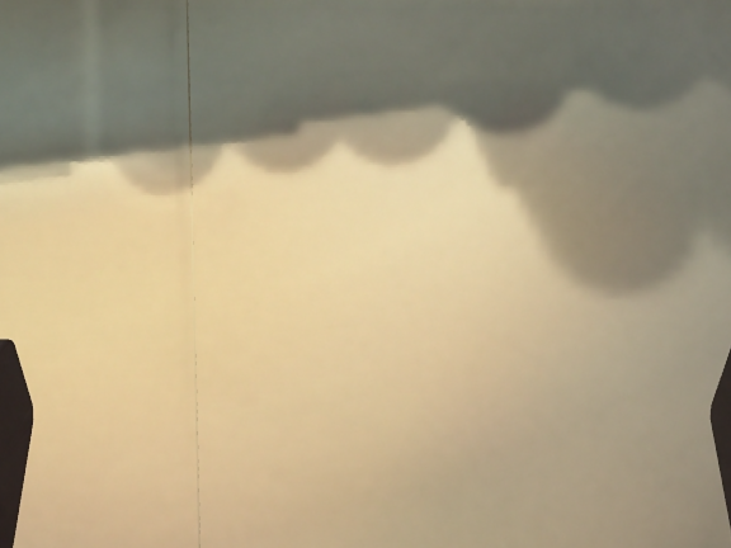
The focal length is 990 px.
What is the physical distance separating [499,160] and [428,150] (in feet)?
0.20

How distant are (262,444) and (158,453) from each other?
0.10 meters

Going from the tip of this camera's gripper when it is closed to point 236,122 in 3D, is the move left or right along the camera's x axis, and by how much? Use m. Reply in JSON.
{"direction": "left", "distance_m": 0.118}

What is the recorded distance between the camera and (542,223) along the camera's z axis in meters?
0.83

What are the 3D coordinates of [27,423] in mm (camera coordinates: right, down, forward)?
(-44, 19, 127)

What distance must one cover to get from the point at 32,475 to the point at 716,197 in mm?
640

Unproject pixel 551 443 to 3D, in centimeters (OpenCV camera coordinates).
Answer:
(15.0, 13.7, 80.5)

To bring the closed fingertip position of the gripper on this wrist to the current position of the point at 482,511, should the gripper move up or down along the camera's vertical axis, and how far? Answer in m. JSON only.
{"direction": "down", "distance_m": 0.180}

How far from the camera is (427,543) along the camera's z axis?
814 mm

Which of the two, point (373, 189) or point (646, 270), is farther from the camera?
point (373, 189)

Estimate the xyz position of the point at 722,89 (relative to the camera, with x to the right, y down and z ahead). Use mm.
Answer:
(291, -151, 816)

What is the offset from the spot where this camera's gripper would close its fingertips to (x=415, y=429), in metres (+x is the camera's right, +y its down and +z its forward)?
(0.041, 0.117, 0.702)

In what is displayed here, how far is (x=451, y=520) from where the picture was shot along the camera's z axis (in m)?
0.81

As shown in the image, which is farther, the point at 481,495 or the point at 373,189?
the point at 373,189

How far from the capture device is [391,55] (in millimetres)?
880

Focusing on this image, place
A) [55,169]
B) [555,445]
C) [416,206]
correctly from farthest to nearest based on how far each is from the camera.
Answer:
[55,169]
[416,206]
[555,445]

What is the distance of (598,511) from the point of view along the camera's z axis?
790 mm

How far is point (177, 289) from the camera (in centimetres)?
89.2

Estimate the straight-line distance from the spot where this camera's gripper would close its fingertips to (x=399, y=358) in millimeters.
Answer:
717

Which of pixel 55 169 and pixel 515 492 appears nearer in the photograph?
pixel 515 492

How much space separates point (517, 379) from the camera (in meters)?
0.82

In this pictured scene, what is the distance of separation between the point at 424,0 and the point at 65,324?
438mm

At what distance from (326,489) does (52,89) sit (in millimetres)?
460

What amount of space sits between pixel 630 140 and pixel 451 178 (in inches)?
5.93

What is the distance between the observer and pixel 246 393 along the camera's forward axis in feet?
2.84

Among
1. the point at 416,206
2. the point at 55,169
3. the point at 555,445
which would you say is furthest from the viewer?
the point at 55,169

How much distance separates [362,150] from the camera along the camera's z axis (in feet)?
2.87
